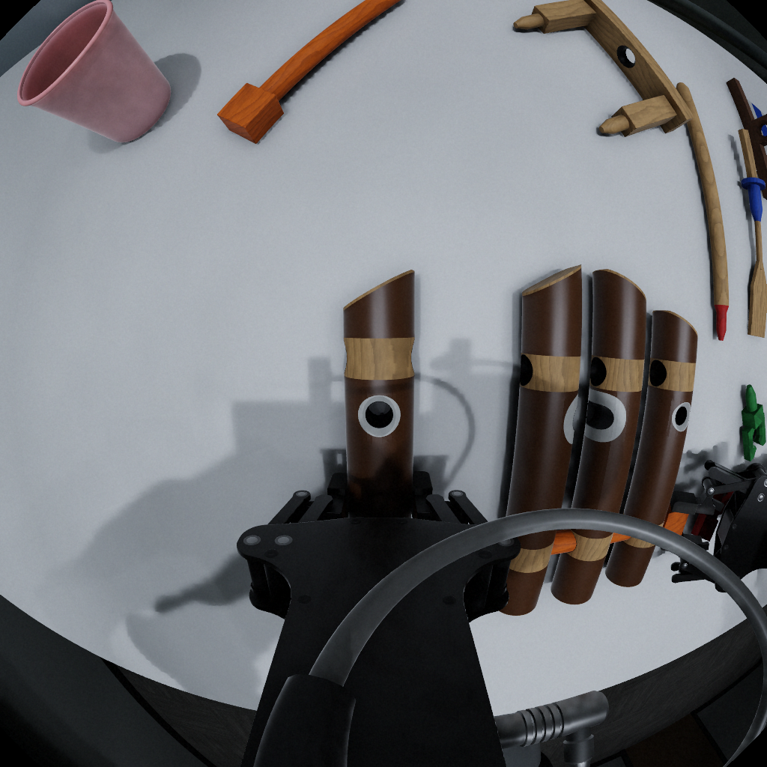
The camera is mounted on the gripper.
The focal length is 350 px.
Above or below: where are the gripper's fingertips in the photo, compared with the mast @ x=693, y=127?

In the photo, the gripper's fingertips are below the mast @ x=693, y=127.

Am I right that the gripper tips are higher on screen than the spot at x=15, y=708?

Yes.

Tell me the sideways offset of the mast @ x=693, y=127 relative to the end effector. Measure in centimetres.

22 centimetres to the right or so.

